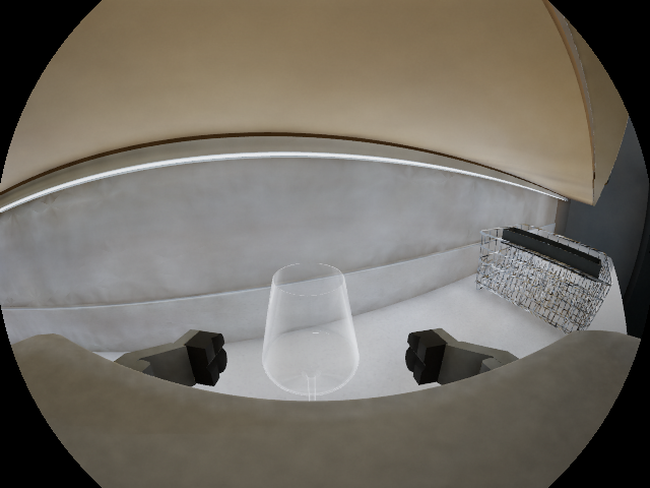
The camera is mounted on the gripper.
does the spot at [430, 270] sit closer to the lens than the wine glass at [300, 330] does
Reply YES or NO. NO.
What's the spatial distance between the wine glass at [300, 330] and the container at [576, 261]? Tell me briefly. Somewhere around 52 cm.
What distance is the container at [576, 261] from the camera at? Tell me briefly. The camera is 25 cm from the container at [576, 261].
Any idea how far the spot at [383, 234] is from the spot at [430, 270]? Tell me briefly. I get 18 cm.
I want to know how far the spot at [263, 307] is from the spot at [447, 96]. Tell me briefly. It comes to 37 cm.
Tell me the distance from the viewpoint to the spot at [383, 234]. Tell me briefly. It's roughly 43 cm from the lens.
